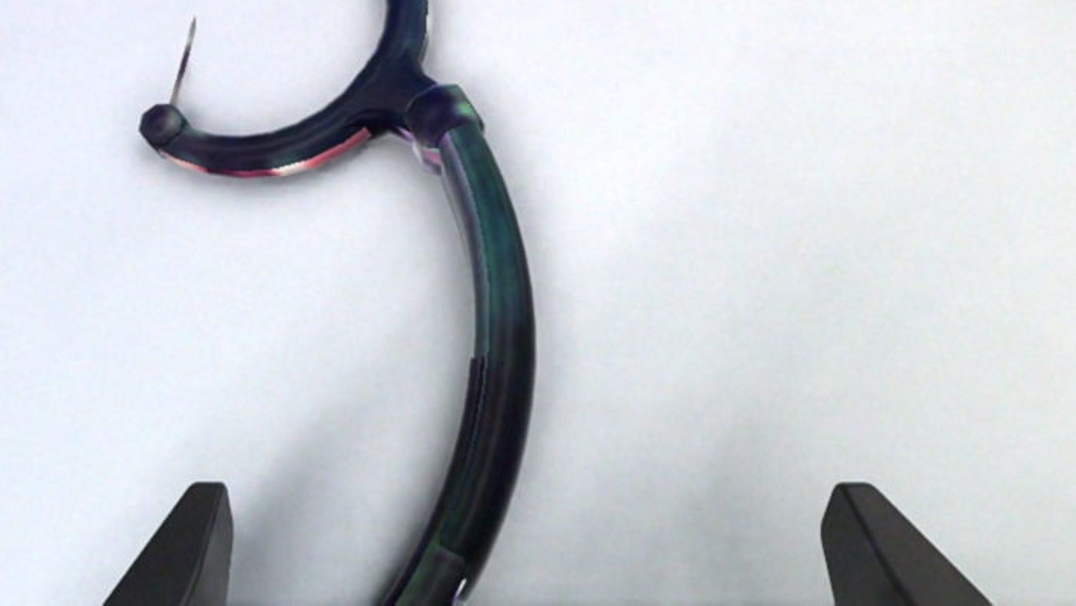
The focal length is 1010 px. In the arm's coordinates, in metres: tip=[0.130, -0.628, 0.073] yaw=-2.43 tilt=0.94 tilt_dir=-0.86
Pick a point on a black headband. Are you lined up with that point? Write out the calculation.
Black headband: at (465, 508)
Spot straight below the gripper: (504, 511)
Gap right in the image ≈ -0.006 m
Gap up in the image ≈ 0.000 m
Image right, in the arm's axes = (cos(yaw), sin(yaw)) = (cos(-2.43), sin(-2.43)) = (-0.757, -0.653)
Image up, in the arm's axes = (-sin(yaw), cos(yaw)) = (0.653, -0.757)
Move = gap right × image right + gap up × image up = -0.006 × (-0.757, -0.653) + 0.000 × (0.653, -0.757) = (0.005, 0.004) m
Goal = tip + move = (0.130, -0.628) + (0.005, 0.004) = (0.135, -0.624) m
Distance to move = √(0.005² + 0.004²) = 0.006 m
Lined up (within 0.02 m)? 0.006 < 0.02, so yes
